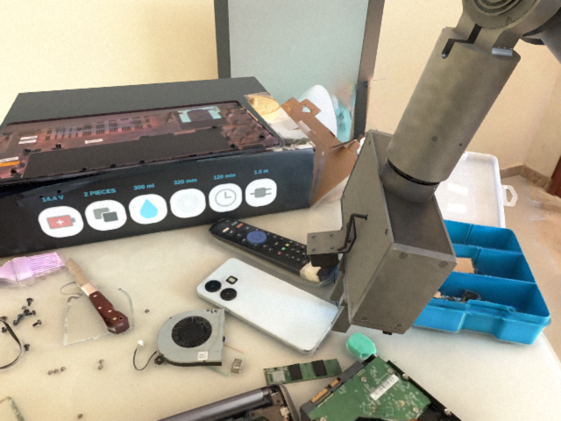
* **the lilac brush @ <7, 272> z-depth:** 51.2 centimetres.
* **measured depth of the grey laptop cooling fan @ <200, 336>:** 45.2 centimetres.
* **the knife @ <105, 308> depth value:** 46.9 centimetres.
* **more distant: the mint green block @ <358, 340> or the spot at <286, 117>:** The spot at <286, 117>.
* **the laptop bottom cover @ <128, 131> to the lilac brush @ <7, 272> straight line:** 24.1 centimetres.
